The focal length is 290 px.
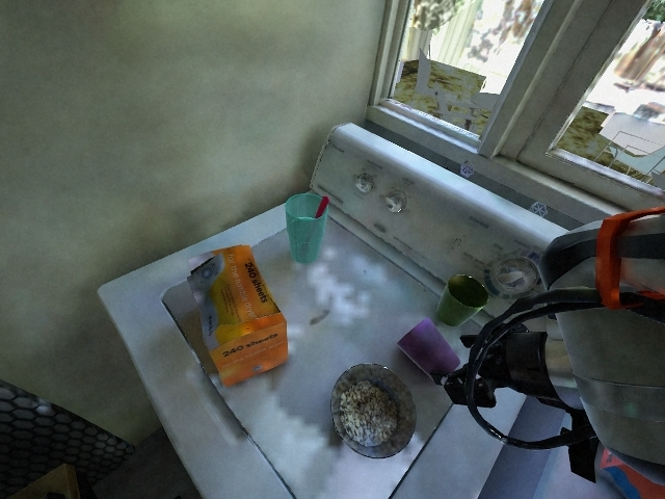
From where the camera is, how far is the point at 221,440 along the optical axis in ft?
1.344

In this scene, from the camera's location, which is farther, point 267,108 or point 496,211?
point 267,108

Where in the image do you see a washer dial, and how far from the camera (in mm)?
(522, 273), 524 mm

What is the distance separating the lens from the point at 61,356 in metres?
0.668

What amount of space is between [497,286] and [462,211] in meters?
0.162

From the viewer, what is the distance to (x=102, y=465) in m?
0.903

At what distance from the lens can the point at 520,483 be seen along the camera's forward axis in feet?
1.570

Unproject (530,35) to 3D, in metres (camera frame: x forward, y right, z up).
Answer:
(0.595, 0.410, 0.443)

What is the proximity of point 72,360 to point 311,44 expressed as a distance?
0.940 metres

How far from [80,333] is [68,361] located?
8.8cm

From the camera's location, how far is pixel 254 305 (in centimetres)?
42.7

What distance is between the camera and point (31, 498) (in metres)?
0.412

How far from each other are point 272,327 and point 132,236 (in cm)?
44.1

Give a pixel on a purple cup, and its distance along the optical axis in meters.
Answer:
(437,359), 0.465 meters

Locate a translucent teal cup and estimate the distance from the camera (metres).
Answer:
(302, 220), 0.547 metres

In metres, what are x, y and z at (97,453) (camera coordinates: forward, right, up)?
(0.852, -0.698, -0.606)

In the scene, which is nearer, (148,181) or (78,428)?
(148,181)

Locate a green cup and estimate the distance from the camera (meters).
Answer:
(461,288), 0.579 meters

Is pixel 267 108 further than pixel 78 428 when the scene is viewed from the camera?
No

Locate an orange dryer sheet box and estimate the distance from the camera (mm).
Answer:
[239,307], 425 mm

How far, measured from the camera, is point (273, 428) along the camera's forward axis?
42.4cm

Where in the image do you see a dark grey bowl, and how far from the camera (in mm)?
(405, 425), 412 mm

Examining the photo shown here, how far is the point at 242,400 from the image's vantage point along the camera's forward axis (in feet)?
1.465
